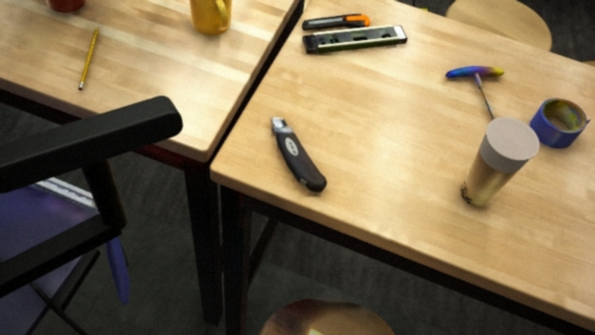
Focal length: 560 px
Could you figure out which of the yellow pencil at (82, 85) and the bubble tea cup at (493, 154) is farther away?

the yellow pencil

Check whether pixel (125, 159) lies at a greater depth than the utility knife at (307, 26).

yep

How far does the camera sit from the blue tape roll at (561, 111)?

1.095 m

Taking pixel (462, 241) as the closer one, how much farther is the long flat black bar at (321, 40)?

0.217 m

